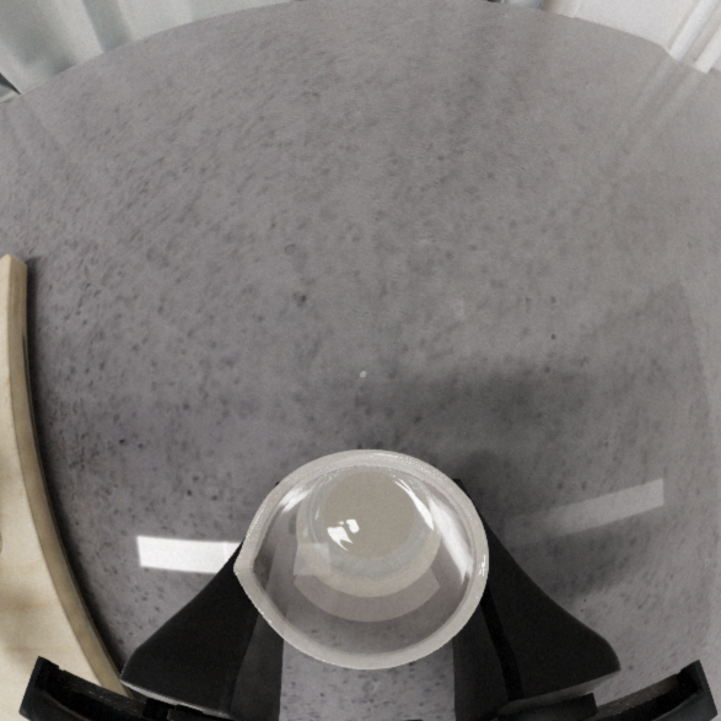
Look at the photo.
depth reading for the point at (64, 563) (cm) = 11.9
sensor-to-clear glass beaker at pixel (356, 536) distance (cm) = 10.5
distance from camera to the point at (236, 525) (cm) = 13.1
depth at the point at (273, 401) (cm) = 14.1
